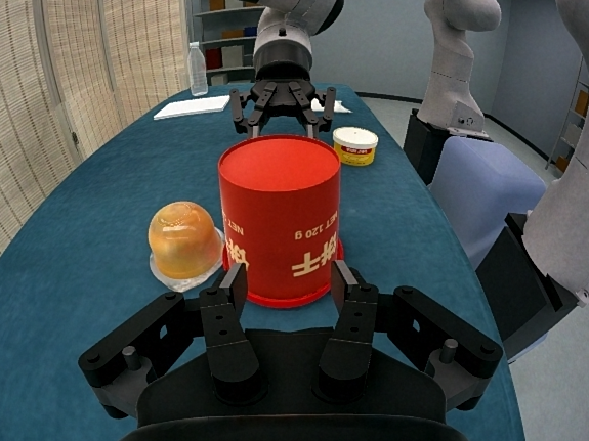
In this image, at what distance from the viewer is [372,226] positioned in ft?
0.965

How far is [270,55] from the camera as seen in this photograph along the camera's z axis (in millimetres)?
286

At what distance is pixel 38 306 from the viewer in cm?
18.3

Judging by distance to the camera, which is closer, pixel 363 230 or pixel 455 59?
pixel 363 230

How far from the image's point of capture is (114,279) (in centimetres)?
22.6

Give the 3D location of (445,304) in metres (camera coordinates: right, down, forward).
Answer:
(0.146, 0.081, 0.210)

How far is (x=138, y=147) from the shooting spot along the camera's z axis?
0.485m

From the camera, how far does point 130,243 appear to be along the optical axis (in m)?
0.269

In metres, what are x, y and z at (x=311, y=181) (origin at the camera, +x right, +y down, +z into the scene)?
(0.011, -0.026, 0.167)

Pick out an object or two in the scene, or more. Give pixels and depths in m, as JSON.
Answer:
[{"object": "small yellow round container", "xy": [348, 153], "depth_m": 0.394}, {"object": "small orange snack cup", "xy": [181, 240], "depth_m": 0.214}, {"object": "large red round tub", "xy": [295, 259], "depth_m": 0.187}, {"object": "clear water bottle", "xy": [197, 83], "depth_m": 0.789}, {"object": "white spiral notebook", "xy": [168, 112], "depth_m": 0.658}]

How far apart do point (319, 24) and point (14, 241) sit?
62.8 cm

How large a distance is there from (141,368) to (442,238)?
0.315m

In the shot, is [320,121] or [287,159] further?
[320,121]

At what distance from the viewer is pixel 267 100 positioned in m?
0.280

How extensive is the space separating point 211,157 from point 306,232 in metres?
0.320

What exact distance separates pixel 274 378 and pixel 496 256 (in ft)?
1.345

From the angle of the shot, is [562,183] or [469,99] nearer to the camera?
[562,183]

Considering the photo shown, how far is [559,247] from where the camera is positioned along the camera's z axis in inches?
7.63
